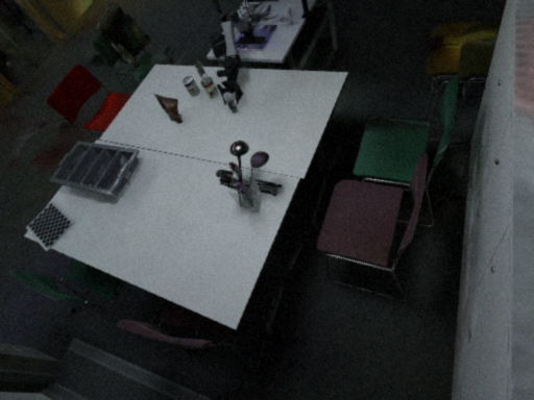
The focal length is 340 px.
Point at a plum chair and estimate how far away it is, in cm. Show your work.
Position in the image: (350, 219)
Edge pixels: (326, 211), (418, 228)
Size in the image = sqrt((418 - 326)^2 + (228 - 211)^2) = 94 px
Actual size ≈ 47.7 cm
Distance from the camera = focal length * actual size / size in the image = 340 * 47.7 / 94 = 172.5 cm
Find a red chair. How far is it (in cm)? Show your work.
Position in the image: (85, 81)
Edge pixels: (69, 122), (101, 82)
Size in the image = sqrt((101 - 69)^2 + (122 - 82)^2) = 51 px
Actual size ≈ 47.0 cm
Distance from the camera = focal length * actual size / size in the image = 340 * 47.0 / 51 = 313.3 cm
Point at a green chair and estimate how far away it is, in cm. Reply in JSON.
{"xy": [384, 134], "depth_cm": 197.6}
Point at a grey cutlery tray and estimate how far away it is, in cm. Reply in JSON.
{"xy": [100, 169], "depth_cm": 203.6}
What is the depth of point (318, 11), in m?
2.796
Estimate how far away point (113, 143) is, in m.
2.211
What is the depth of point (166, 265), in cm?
160.6
